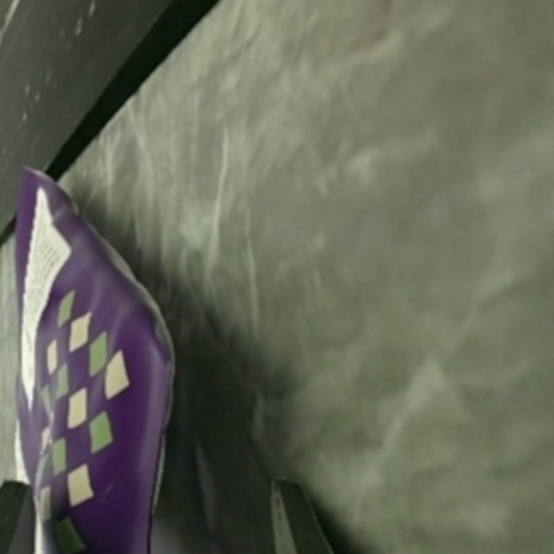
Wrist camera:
How far is the flat purple candy bag at column 88, row 354 from where the picture was taken?
[1] 31 millimetres [2] 282 millimetres [3] 64 millimetres [4] 135 millimetres
Answer: [4]
Depth estimate for the point at column 361, row 442, please.
[1] 59 millimetres [2] 123 millimetres
Answer: [2]
Is the point at column 288, row 428 less than 100 millimetres out from the lens?
[1] No [2] Yes
Answer: [1]
How far away from the viewer does the point at column 284, row 281 sit?
[1] 431 millimetres [2] 79 millimetres [3] 245 millimetres [4] 139 millimetres
Answer: [4]
Is the point at column 510, row 484 nearer than 200 millimetres to the camera or not?
[1] Yes [2] No
Answer: [1]
dist the point at column 460, row 459 to the flat purple candy bag at column 88, row 354?
[1] 53 millimetres [2] 77 millimetres
Answer: [2]
farther from camera: the point at column 460, row 459 or the point at column 296, row 513?
[1] the point at column 460, row 459 [2] the point at column 296, row 513
Answer: [2]
